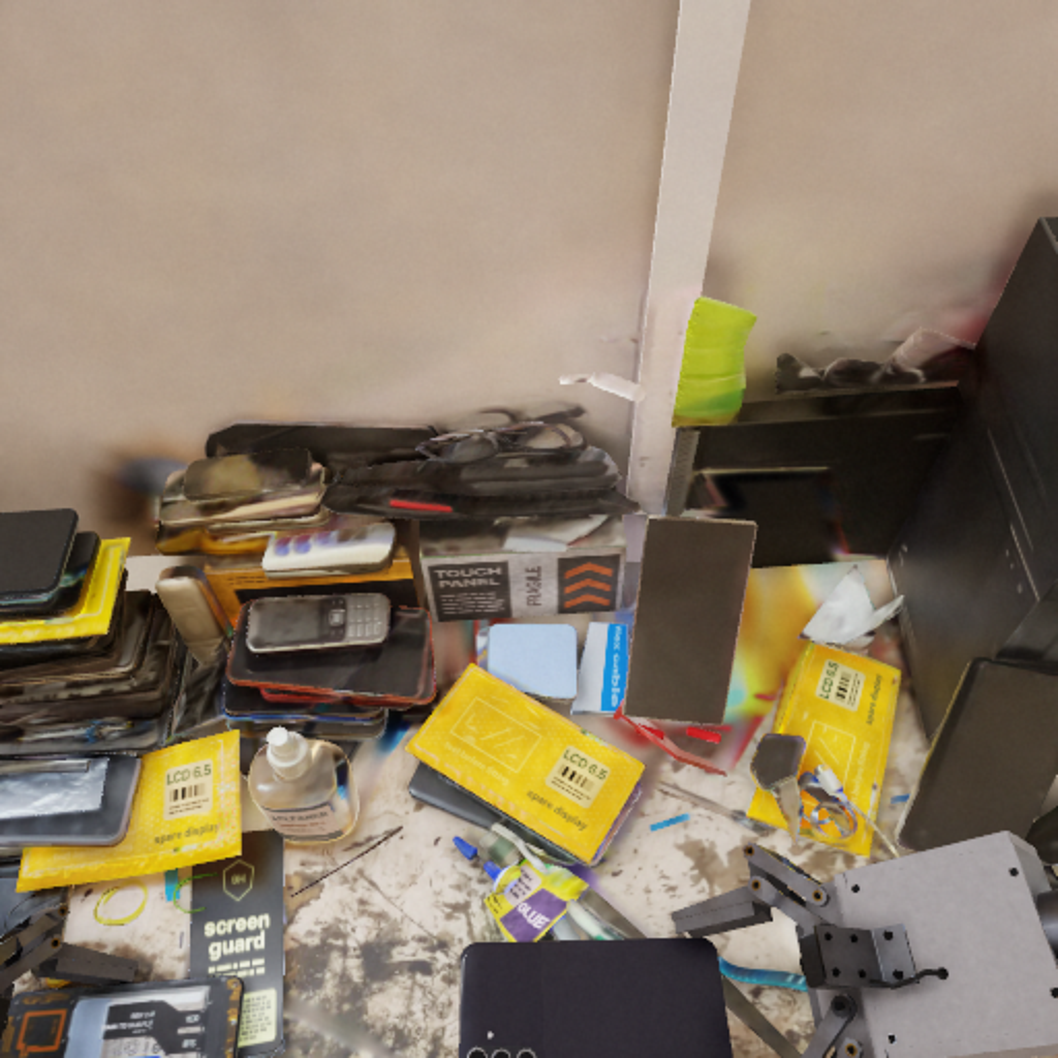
**Estimate which is larger: the keypad phone seen at (294, 635) or the yellow packet seen at (525, 742).**
yellow packet

**In this image, is the yellow packet seen at (525, 742) narrower than 12 cm?**
Yes.

**Depth of the keypad phone seen at (294, 635) from the viewer? In cm, please.**
69.2

